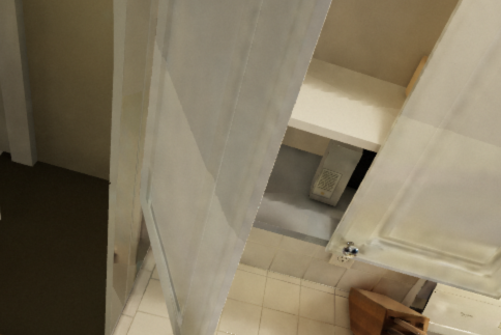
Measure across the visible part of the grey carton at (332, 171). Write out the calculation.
Real size ≈ 7.2 cm
Edges: (318, 165), (349, 179)
Size in the image = √((349 − 318)² + (179 − 165)²) = 34 px
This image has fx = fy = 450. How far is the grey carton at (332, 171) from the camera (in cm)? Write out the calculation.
Depth = focal length × real size ÷ size in the image = 450 × 7.2 ÷ 34 = 95.3 cm
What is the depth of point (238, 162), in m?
0.39
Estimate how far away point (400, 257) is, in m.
0.88
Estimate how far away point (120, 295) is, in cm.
158.0
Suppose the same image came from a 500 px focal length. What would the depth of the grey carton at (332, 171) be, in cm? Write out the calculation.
Depth = focal length × real size ÷ size in the image = 500 × 7.2 ÷ 34 = 105.9 cm
